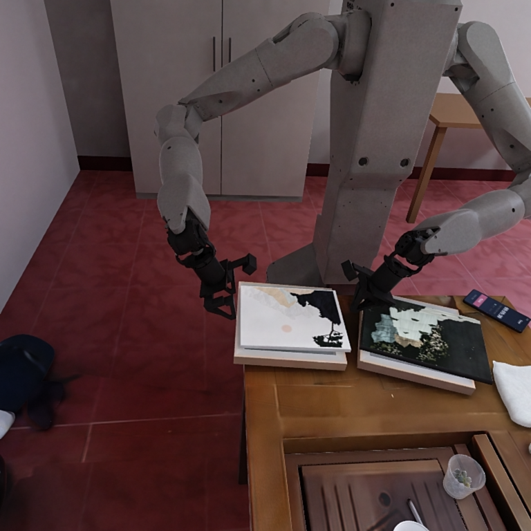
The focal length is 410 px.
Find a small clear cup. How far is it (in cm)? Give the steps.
Position in the image: (449, 478)
Endpoints: (443, 485), (479, 464)
Size in pixels = √((479 - 443)² + (485 - 464)²) = 42 px
Real size ≈ 8.2 cm
Depth = focal length · real size / size in pixels = 410 · 8.2 / 42 = 80.0 cm
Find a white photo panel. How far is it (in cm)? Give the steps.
Position in the image: (295, 310)
Endpoints: (240, 316), (343, 320)
Size in pixels = √((343 - 240)² + (320 - 316)²) = 103 px
Real size ≈ 25.8 cm
Depth = focal length · real size / size in pixels = 410 · 25.8 / 103 = 102.7 cm
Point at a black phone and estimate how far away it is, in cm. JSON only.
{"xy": [515, 323], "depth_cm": 112.1}
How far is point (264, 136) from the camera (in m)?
2.739
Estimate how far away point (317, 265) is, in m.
1.720
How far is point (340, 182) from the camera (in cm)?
124.8
